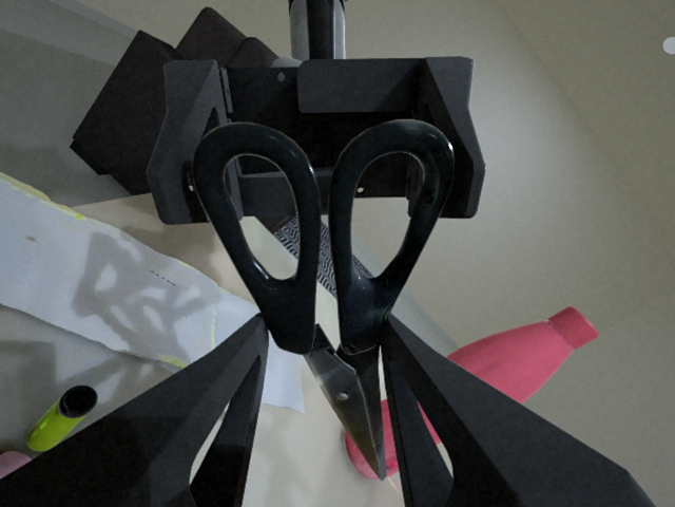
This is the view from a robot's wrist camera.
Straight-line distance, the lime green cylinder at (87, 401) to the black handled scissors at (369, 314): 19.3cm.
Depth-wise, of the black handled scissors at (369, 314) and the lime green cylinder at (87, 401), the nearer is the black handled scissors.
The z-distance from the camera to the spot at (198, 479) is 8.3cm.
